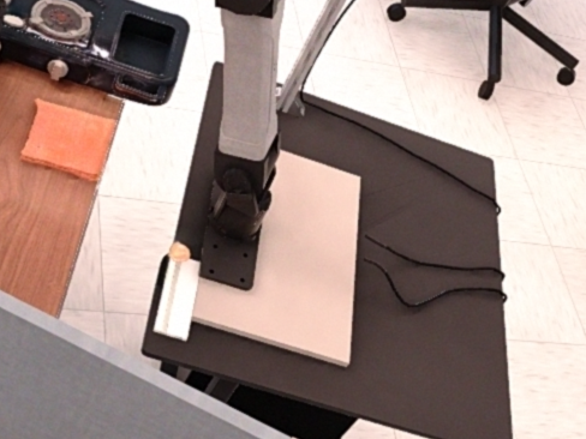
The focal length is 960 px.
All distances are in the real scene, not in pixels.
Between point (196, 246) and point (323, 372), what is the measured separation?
0.737 ft

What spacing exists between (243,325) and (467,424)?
0.308 meters

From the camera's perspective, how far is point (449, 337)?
4.200ft

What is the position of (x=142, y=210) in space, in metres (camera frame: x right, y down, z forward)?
(-0.337, -0.020, 2.147)

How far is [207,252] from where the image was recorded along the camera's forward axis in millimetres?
1194

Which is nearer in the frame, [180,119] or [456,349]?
[456,349]

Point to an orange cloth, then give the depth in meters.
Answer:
[51, 139], 1.212 meters

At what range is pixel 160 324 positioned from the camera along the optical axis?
111.7cm

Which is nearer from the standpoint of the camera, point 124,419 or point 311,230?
point 124,419

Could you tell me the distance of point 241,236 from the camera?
1220mm

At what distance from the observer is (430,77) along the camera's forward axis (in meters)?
2.859

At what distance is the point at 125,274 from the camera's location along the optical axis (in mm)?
2025

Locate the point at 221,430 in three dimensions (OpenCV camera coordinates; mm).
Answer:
(-64, 188, 856)

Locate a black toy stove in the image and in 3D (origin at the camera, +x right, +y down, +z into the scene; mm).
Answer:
(78, 44), at (-288, -235, 1288)

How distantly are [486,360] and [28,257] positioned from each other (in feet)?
1.988

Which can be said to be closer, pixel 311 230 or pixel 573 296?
pixel 311 230

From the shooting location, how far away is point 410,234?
1372 mm

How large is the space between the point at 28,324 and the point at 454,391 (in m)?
0.600

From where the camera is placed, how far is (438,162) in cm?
149.3
